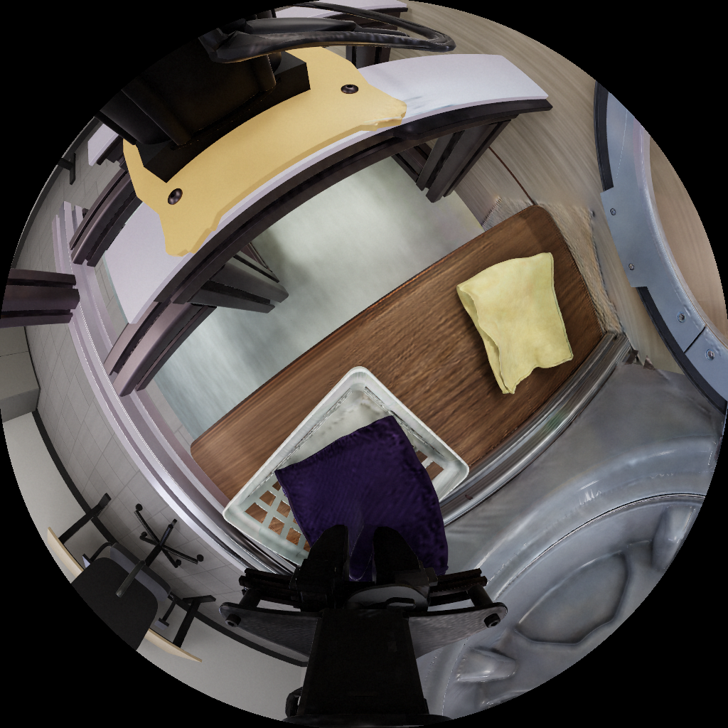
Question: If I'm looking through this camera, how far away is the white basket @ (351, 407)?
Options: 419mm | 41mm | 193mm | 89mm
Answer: 193mm

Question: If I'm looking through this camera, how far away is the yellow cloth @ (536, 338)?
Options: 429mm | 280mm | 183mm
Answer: 183mm

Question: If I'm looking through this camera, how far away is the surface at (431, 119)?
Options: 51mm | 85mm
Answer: 85mm

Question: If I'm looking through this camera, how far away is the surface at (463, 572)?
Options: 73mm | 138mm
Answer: 73mm

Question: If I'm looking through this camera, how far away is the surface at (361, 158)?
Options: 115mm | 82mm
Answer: 115mm

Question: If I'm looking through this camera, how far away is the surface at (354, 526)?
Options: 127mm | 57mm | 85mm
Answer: 127mm

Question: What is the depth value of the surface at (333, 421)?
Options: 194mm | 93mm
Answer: 194mm

